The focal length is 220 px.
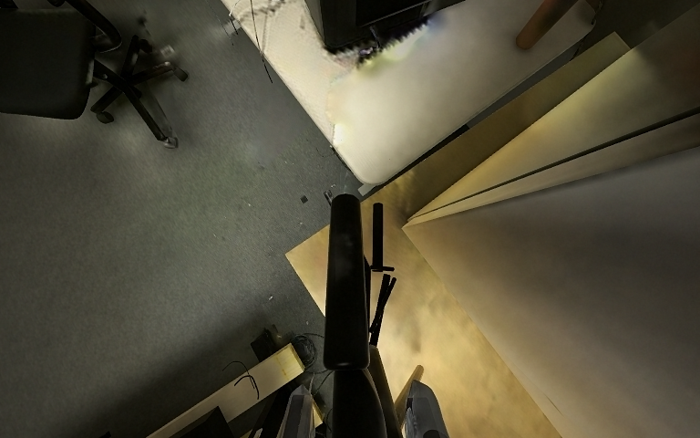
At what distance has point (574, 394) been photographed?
151 millimetres

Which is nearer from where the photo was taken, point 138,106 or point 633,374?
point 633,374

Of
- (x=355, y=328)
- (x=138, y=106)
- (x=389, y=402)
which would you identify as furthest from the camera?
(x=138, y=106)

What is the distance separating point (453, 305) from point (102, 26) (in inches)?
56.83

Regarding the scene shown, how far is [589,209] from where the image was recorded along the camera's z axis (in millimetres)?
64

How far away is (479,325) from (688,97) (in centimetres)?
24.5

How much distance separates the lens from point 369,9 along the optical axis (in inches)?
18.73

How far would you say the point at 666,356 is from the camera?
0.073 m

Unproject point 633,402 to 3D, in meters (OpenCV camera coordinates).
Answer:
(0.134, 0.087, 0.102)

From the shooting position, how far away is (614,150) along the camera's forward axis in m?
0.063

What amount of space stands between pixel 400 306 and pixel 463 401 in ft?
0.487

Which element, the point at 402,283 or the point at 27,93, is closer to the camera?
the point at 402,283

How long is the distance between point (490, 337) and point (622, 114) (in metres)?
0.233

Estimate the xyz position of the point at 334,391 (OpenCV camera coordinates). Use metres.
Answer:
(-0.005, 0.058, 0.073)

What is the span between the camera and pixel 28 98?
794 mm

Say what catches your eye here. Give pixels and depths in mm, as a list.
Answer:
- office chair [56, 48]: 813 mm
- reddish-brown tumbler [542, 21]: 483 mm
- black tripod [351, 416]: 64 mm

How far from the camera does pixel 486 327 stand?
8.99 inches

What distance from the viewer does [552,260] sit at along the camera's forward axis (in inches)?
3.51
